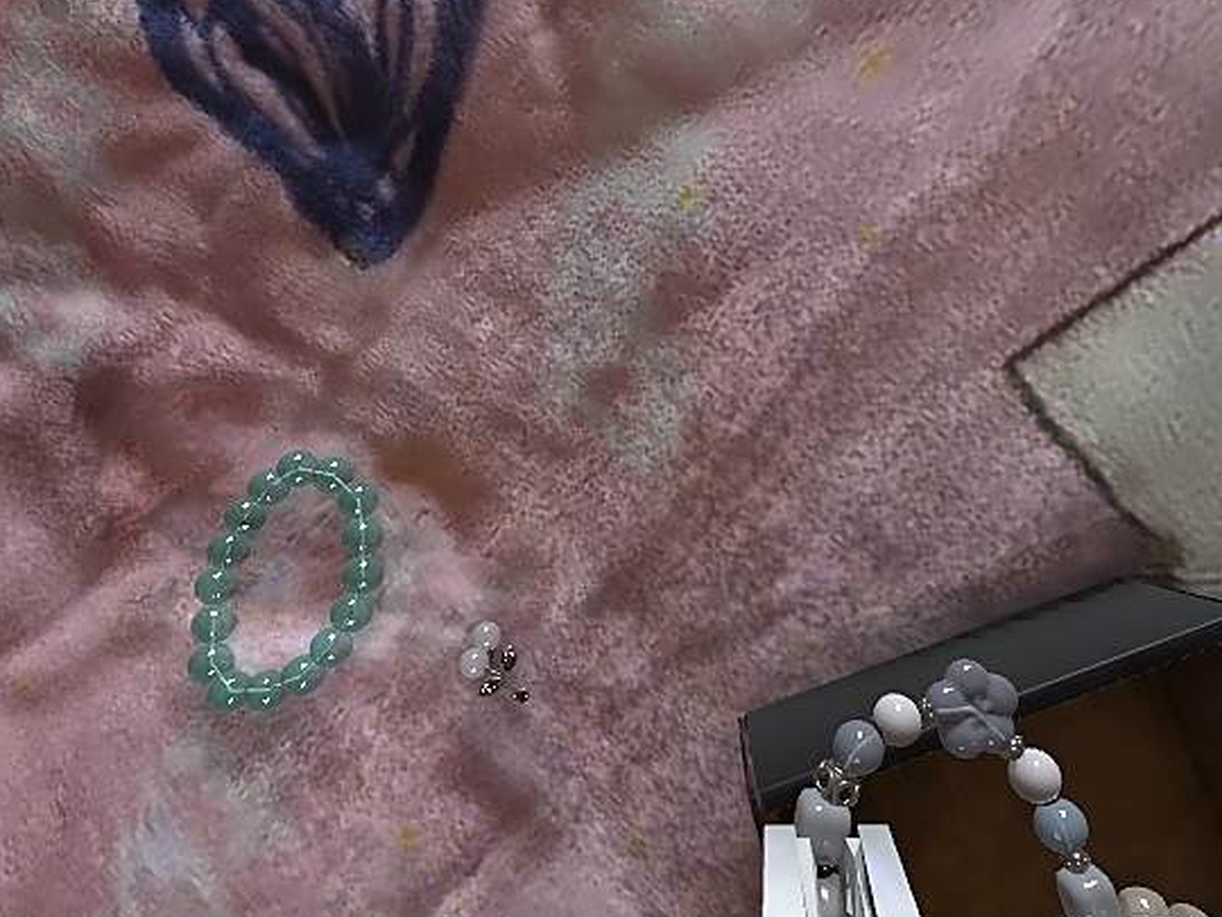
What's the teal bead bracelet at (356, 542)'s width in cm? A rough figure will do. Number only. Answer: 5
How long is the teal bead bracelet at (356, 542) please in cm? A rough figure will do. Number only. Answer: 7
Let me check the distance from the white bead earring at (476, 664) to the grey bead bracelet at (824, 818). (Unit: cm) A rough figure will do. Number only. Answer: 13
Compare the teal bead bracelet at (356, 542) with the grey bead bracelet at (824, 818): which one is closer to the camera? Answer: grey bead bracelet
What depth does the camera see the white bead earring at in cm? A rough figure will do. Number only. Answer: 19
